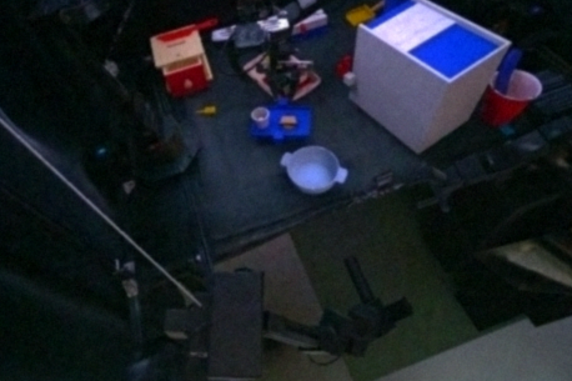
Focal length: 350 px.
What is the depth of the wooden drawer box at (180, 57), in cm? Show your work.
Physical size ≈ 14.8 cm
Edge pixels: (154, 62), (204, 54)
Size in the image = √((204 - 154)² + (62 - 54)²) = 51 px
Distance = focal length × physical size / size in the image = 350 × 14.8 / 51 = 101.6 cm
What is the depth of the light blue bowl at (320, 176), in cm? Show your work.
Physical size ≈ 12.3 cm
Edge pixels: (290, 179), (335, 157)
Size in the image = √((335 - 290)² + (179 - 157)²) = 50 px
Distance = focal length × physical size / size in the image = 350 × 12.3 / 50 = 86.1 cm
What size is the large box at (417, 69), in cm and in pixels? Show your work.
Physical size ≈ 31.4 cm
Edge pixels: (357, 33), (475, 104)
Size in the image = √((475 - 357)² + (104 - 33)²) = 138 px
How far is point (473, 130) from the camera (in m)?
0.870
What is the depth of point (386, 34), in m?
0.757
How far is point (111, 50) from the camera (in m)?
1.166
